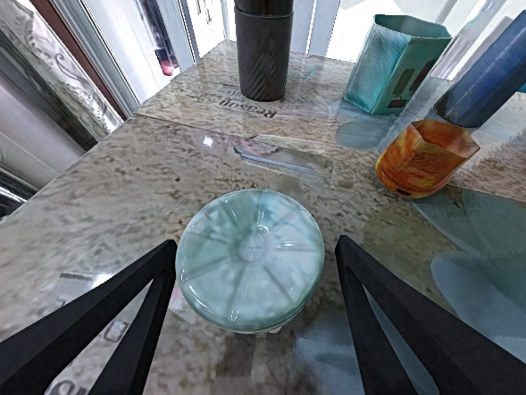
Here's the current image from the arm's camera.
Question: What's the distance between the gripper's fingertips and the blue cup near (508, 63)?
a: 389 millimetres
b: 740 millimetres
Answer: a: 389 millimetres

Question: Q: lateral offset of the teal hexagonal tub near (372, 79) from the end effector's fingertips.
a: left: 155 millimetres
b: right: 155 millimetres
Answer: b: right: 155 millimetres

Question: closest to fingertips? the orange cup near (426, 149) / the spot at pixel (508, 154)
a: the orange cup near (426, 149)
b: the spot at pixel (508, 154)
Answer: a: the orange cup near (426, 149)

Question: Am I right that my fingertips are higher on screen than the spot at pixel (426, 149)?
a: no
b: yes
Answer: a: no

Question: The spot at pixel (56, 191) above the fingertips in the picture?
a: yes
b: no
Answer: a: yes

